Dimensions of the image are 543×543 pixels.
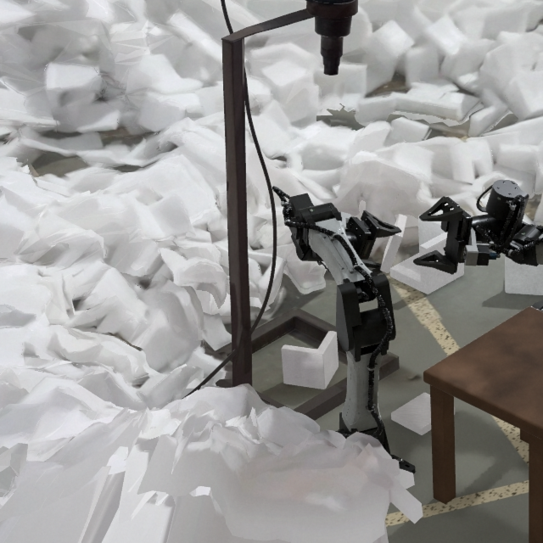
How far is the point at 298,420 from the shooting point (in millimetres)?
3422

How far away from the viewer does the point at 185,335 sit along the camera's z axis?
12.977ft

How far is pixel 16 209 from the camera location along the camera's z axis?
407.8cm

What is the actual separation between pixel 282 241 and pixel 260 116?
0.567 metres

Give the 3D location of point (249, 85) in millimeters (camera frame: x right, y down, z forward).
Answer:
(-56, -468, 4812)

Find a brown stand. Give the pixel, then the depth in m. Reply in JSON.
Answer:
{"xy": [240, 203], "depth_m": 3.679}

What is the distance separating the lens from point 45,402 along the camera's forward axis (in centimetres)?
333.9

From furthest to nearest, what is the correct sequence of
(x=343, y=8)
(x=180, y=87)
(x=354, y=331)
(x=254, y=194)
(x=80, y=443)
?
1. (x=180, y=87)
2. (x=254, y=194)
3. (x=343, y=8)
4. (x=354, y=331)
5. (x=80, y=443)

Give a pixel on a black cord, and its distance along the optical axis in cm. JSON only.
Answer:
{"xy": [245, 78], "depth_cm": 359.6}

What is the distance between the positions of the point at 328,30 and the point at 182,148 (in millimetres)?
826

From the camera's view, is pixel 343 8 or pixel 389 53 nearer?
pixel 343 8

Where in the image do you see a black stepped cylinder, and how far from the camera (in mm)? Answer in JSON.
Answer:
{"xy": [336, 36], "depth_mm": 3698}

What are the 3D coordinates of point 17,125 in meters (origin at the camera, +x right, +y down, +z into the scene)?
(-0.635, -0.363, 4.782)

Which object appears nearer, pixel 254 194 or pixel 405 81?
pixel 254 194

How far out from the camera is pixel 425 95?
16.042ft

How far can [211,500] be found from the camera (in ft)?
10.068

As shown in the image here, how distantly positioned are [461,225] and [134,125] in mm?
1188

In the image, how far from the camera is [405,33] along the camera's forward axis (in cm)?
506.2

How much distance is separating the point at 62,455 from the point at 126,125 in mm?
1680

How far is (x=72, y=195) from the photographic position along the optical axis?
4.365 metres
